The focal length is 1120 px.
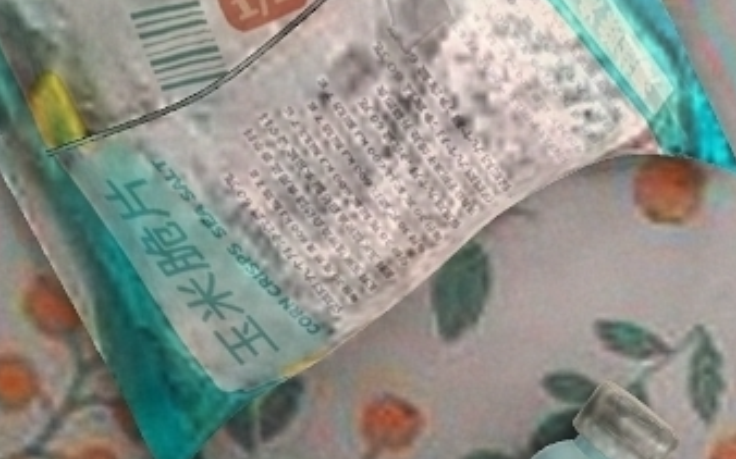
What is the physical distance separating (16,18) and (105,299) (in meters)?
0.090

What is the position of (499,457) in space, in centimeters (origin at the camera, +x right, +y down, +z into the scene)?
(4.6, 8.1, 38.8)

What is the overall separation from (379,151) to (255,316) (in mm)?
65

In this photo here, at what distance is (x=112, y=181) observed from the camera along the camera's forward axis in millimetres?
355

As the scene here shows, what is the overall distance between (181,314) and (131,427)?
0.065 m

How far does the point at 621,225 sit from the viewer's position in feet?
1.220

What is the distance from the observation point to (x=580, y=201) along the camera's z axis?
372 millimetres

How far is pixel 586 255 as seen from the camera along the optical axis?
0.374 m

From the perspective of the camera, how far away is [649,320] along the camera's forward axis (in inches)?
14.79

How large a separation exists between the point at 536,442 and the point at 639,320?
2.21 inches

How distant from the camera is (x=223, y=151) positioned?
0.336 metres

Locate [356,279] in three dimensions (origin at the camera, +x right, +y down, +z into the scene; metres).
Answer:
(-0.003, 0.015, 0.342)

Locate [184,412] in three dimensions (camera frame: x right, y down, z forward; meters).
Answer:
(-0.060, 0.061, 0.372)

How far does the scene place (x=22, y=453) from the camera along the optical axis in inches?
15.91

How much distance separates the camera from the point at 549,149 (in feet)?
1.092

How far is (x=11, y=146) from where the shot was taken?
36.6cm
